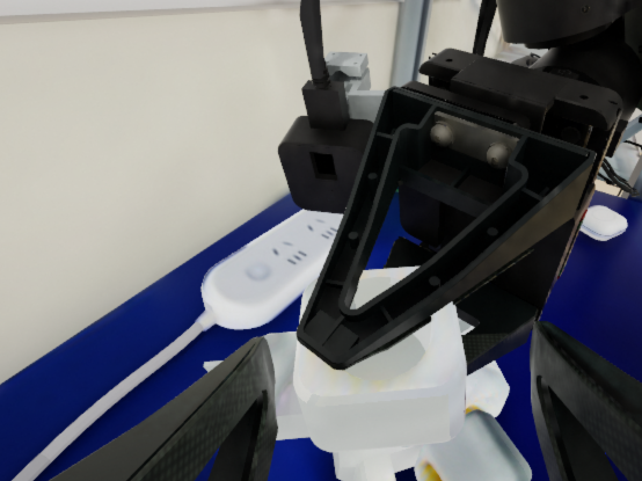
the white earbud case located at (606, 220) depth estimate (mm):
404
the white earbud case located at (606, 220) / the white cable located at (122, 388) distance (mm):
465
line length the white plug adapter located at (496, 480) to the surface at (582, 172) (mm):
170
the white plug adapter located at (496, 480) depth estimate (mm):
192
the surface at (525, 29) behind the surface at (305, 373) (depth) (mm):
61
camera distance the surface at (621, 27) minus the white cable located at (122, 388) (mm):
-105
